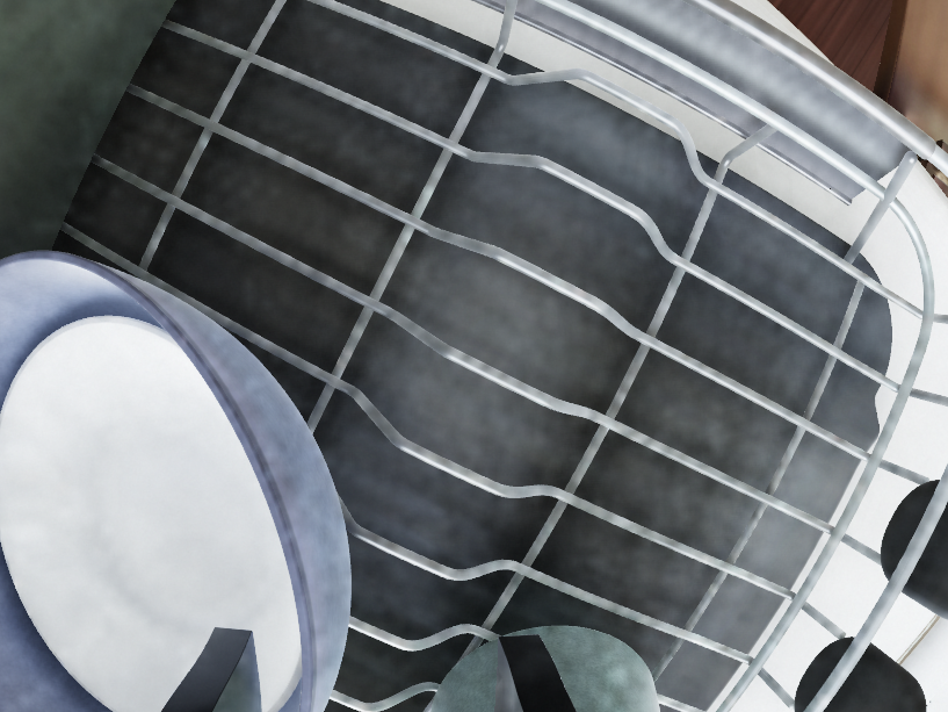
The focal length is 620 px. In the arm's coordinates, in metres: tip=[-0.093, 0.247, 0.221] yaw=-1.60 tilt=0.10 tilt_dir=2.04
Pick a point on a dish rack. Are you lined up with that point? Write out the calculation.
Dish rack: pixel (515, 381)
Where the gripper would land: (428, 468)
Offset right in the image ≈ 0.028 m
Offset up in the image ≈ 0.043 m
Image right, in the arm's axes = (cos(yaw), sin(yaw)) = (cos(-1.60), sin(-1.60)) = (-0.029, -1.000)
Image up, in the arm's axes = (-sin(yaw), cos(yaw)) = (1.000, -0.029)
Move = offset right * image right + offset up * image up = 0.028 * (-0.029, -1.000) + 0.043 * (1.000, -0.029) = (0.042, -0.029) m
New position = tip + move = (-0.093, 0.247) + (0.042, -0.029) = (-0.051, 0.218) m
Distance to move = sqrt(0.042^2 + (-0.029)^2) = 0.051 m
Lined up (within 0.02 m)? 0.051 >= 0.02, so no
